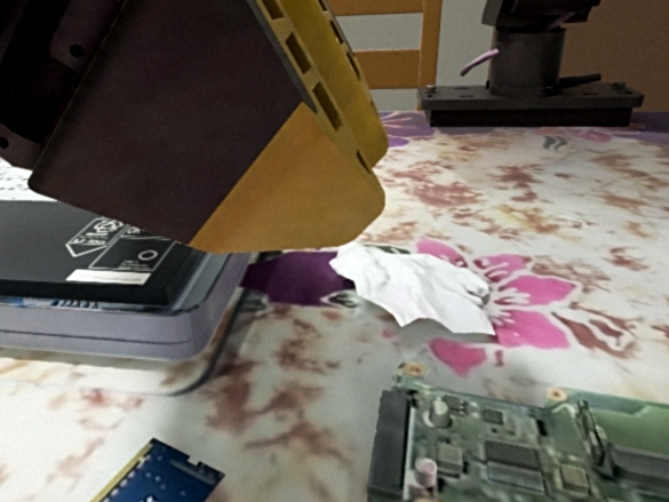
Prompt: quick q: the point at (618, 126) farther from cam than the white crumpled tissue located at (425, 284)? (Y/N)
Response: Y

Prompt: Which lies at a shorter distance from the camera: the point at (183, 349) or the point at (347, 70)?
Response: the point at (347, 70)

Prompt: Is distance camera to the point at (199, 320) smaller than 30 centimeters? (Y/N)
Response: Y

